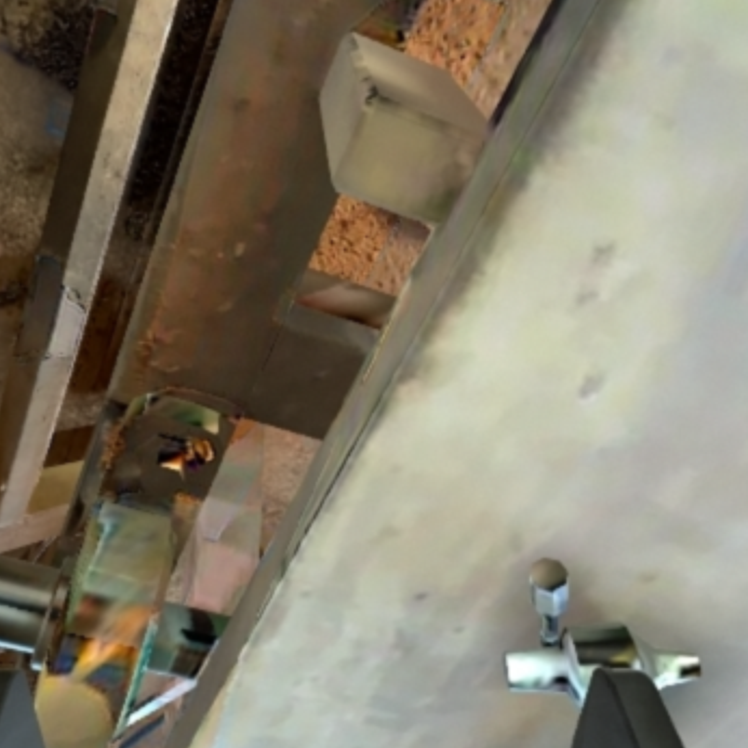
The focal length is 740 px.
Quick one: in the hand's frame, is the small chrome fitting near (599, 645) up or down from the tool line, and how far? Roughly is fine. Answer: Down 9cm.
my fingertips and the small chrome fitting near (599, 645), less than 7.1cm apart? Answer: Nope.
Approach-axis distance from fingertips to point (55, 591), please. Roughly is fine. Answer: About 14cm.
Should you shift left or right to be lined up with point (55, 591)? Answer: Left.
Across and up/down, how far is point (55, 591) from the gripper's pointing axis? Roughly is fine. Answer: Left 10cm; down 15cm.
